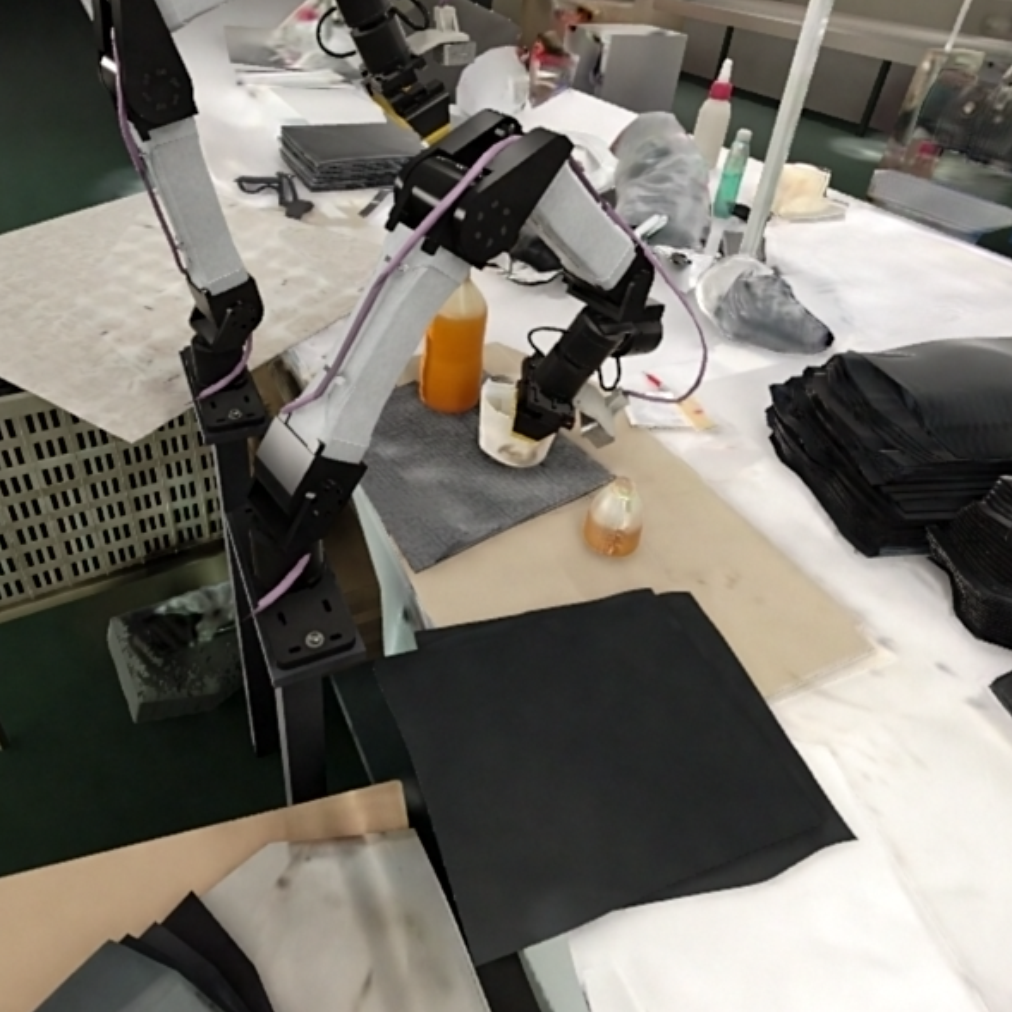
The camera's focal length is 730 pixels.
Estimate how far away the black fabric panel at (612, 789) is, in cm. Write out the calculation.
True span ~ 26.8 cm
Opposite edges: (550, 606), (648, 895)
Span in the image = sqrt((648 - 550)**2 + (895 - 606)**2) = 305 px
Distance = focal length * true span / span in the image = 730 * 26.8 / 305 = 64.1 cm
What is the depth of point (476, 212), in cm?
55.1
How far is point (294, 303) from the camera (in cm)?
132.6
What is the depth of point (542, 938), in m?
0.527
